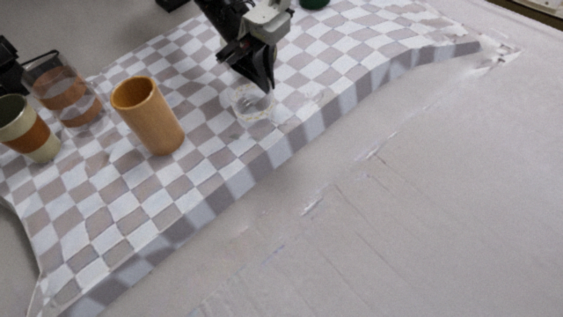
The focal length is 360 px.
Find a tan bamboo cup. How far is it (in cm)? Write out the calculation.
Pixel: (140, 97)
Edges: (123, 81), (177, 149)
Span in pixels = √((177 - 123)² + (149 - 81)²) = 87 px
Real span ≈ 13.6 cm
Depth = focal length · real span / span in pixels = 360 · 13.6 / 87 = 56.3 cm
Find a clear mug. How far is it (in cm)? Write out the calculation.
Pixel: (72, 97)
Edges: (50, 113), (84, 79)
Span in pixels = √((84 - 50)² + (113 - 79)²) = 48 px
Real span ≈ 8.1 cm
Depth = focal length · real span / span in pixels = 360 · 8.1 / 48 = 60.8 cm
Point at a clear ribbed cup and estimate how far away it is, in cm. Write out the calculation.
Pixel: (261, 105)
Edges: (231, 106), (274, 96)
Span in pixels = √((274 - 231)² + (106 - 96)²) = 44 px
Real span ≈ 7.2 cm
Depth = focal length · real span / span in pixels = 360 · 7.2 / 44 = 58.9 cm
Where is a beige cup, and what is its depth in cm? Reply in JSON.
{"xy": [35, 140], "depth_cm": 60.0}
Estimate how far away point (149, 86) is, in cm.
56.1
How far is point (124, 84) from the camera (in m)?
0.55
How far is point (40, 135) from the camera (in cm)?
60.6
